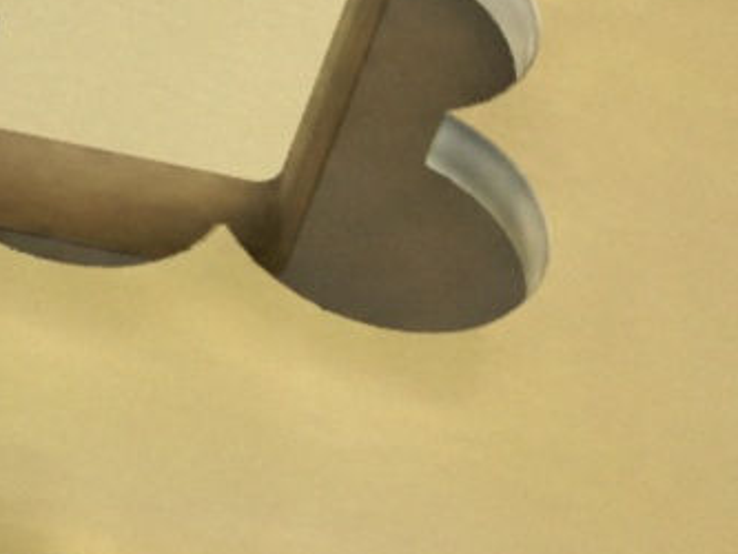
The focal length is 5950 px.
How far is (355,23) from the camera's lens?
383 millimetres

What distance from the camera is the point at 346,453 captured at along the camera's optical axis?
0.32 metres

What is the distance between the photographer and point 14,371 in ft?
1.04

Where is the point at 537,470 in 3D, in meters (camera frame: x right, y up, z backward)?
(0.009, -0.011, -0.324)

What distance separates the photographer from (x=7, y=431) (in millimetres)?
314

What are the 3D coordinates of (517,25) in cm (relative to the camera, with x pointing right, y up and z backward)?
(0.9, 1.5, -35.4)

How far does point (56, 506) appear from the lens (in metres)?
0.31

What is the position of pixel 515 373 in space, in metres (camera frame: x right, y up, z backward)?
(0.008, -0.005, -0.329)

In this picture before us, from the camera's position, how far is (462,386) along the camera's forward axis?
1.072ft

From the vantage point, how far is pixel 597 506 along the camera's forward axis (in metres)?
0.32

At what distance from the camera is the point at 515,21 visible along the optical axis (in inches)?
13.97

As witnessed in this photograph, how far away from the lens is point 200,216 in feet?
1.29
